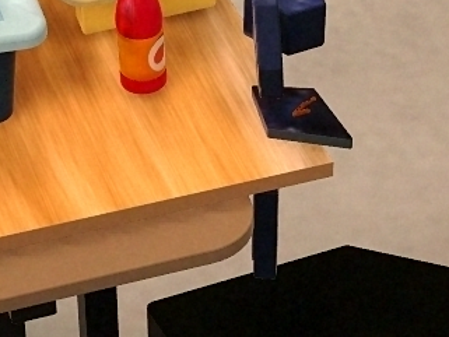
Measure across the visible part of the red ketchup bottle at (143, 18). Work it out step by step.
Real size ≈ 3.2 cm
Edge pixels: (114, 22), (161, 17)
Size in pixels = sqrt((161 - 114)^2 + (22 - 17)^2) = 47 px
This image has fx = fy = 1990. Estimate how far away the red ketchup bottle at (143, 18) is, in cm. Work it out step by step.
Depth = focal length * real size / size in pixels = 1990 * 3.2 / 47 = 135.5 cm
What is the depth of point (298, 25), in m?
1.36
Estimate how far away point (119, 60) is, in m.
1.39
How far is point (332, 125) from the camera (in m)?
1.35
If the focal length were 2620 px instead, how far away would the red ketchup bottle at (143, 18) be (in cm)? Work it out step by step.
Depth = focal length * real size / size in pixels = 2620 * 3.2 / 47 = 178.4 cm
